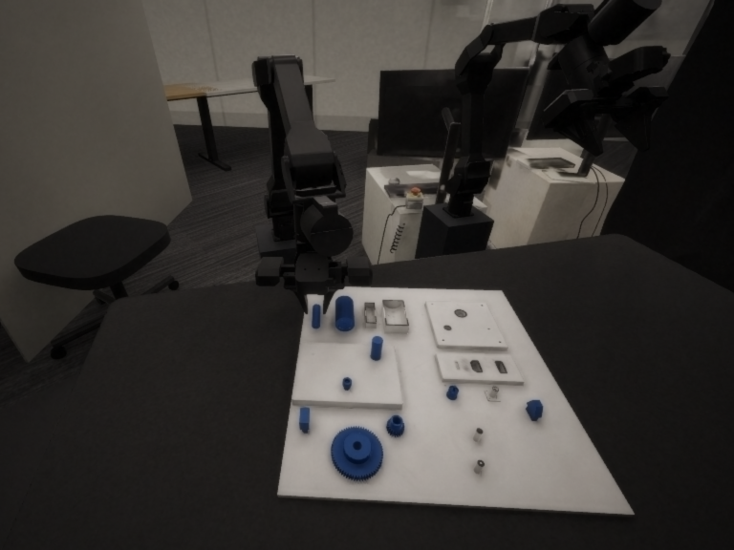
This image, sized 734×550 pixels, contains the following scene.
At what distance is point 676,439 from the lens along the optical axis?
0.490m

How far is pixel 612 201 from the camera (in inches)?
75.72

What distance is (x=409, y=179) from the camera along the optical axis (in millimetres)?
1875

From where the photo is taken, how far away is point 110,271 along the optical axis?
1.102m

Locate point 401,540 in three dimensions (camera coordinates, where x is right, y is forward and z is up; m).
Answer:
(0.032, 0.358, -0.274)

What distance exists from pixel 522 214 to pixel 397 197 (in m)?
0.821

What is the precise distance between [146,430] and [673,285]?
993mm

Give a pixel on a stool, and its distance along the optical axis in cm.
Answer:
(61, 261), 113.0 cm

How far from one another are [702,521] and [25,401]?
1.865m

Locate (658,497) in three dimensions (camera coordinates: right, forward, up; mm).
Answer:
(319, 428, -249)

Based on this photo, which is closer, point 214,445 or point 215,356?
point 214,445

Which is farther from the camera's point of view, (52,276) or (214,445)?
(52,276)

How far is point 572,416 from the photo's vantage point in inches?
19.46

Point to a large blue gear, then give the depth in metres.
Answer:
(354,453), 0.399 metres

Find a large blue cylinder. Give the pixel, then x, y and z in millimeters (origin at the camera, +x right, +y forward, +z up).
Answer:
[343,325], at (-45, 575, -85)

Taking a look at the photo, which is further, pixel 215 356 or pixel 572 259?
pixel 572 259

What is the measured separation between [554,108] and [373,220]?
1403mm

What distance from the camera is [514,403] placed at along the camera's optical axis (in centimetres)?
50.2

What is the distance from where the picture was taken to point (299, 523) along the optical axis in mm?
357

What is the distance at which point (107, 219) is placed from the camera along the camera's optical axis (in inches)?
55.47
